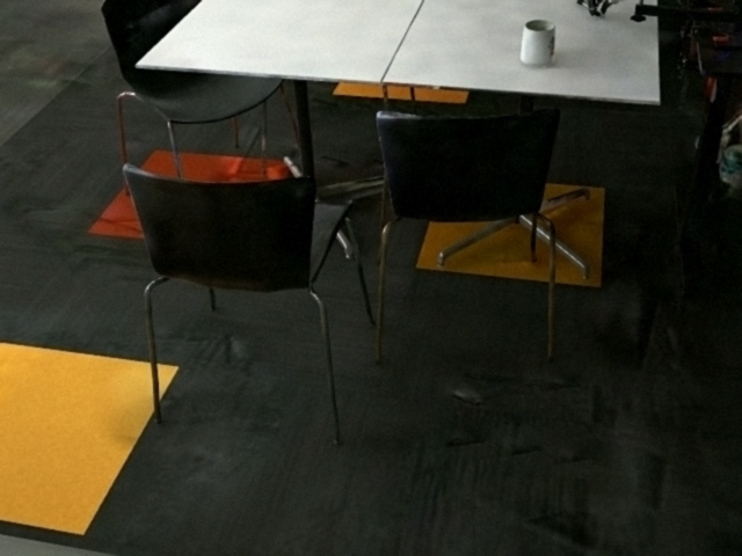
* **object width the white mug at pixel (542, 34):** 9 centimeters
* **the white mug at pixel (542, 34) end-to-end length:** 14 centimeters
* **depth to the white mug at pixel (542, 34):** 249 centimeters
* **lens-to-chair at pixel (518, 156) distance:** 227 centimeters
